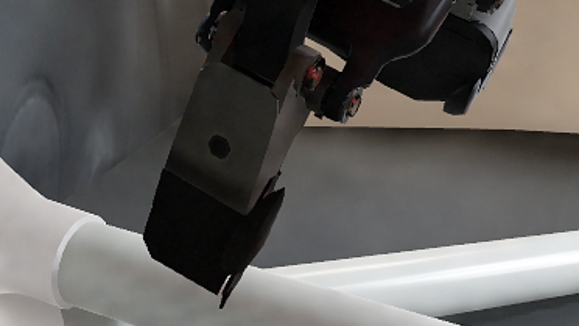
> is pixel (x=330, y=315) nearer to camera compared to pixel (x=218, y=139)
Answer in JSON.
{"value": false}
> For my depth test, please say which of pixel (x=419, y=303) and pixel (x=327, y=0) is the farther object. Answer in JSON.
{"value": "pixel (x=419, y=303)"}
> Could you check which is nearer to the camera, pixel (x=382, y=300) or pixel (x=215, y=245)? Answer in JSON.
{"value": "pixel (x=215, y=245)"}
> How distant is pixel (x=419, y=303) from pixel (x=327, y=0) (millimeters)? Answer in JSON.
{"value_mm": 192}
